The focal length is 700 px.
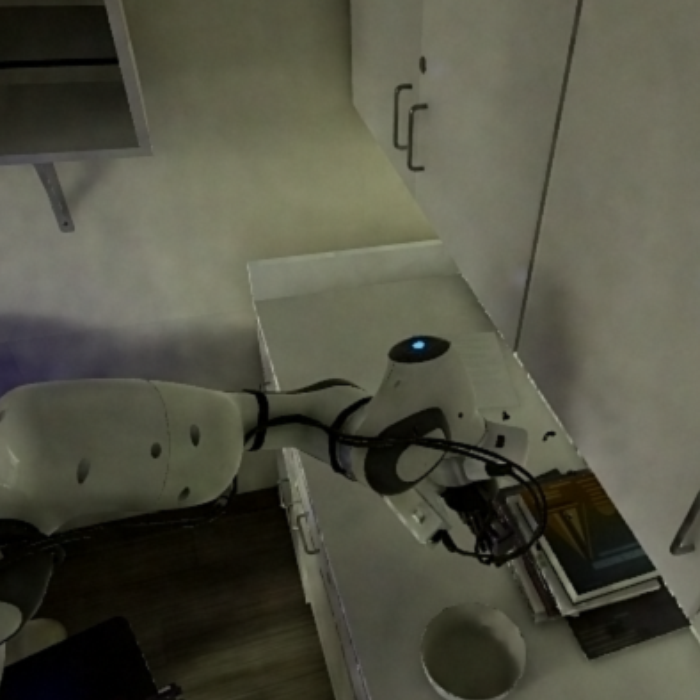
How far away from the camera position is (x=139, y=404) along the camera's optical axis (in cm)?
57.6

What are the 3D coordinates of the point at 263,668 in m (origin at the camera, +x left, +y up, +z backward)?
(0.246, -0.929, -1.985)

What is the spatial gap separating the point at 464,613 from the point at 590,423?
0.501 meters

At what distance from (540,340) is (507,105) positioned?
0.288 metres

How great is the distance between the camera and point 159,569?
2273 millimetres

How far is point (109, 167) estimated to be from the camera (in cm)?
166.2

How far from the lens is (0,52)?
1.267 metres

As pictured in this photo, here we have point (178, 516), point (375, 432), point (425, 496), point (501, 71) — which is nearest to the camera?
point (375, 432)

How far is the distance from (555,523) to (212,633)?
1.281 m

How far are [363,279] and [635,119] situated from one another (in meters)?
1.326

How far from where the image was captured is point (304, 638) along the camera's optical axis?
6.733ft

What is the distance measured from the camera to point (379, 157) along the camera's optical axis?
1780 mm

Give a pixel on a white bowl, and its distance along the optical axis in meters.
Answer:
[471, 649], 1.113 meters

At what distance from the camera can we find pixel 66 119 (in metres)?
1.409

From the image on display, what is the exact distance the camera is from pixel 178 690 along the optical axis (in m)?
1.115

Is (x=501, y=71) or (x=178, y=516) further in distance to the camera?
(x=178, y=516)

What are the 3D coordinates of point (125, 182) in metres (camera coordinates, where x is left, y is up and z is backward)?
(0.468, 0.346, -1.687)
